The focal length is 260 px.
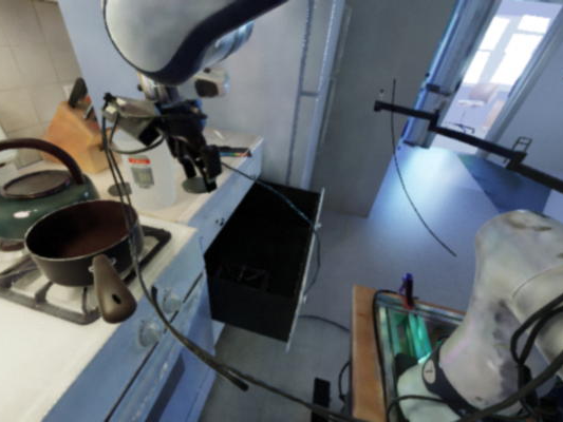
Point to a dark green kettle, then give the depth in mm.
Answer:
(11, 219), 489 mm

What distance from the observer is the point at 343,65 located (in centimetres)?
184.5

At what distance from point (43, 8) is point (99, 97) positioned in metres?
0.448

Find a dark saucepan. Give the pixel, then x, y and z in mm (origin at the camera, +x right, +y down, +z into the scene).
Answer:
(83,246), at (-436, 78, 554)

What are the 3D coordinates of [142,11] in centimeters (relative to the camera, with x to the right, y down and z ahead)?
(-11.5, -16.4, 20.8)

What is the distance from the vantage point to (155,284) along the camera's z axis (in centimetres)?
53.1

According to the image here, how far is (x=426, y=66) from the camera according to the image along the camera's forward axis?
1.751m

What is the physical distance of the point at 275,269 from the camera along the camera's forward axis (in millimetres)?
1226

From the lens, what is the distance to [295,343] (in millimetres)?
1399

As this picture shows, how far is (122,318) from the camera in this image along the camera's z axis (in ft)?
1.061

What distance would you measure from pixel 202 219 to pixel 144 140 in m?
0.483

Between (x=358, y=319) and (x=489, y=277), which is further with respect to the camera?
(x=358, y=319)

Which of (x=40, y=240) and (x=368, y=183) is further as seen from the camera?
(x=368, y=183)

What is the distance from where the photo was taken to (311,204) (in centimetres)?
142.9

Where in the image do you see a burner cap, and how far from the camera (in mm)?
(198, 187), 501 mm

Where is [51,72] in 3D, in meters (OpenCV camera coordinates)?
(-0.766, -0.461, 0.831)

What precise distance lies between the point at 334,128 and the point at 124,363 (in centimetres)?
201.0

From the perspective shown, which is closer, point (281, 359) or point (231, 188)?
point (231, 188)

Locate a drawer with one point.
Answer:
(216,217)

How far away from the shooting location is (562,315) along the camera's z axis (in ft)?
0.840

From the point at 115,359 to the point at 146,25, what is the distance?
0.509 meters
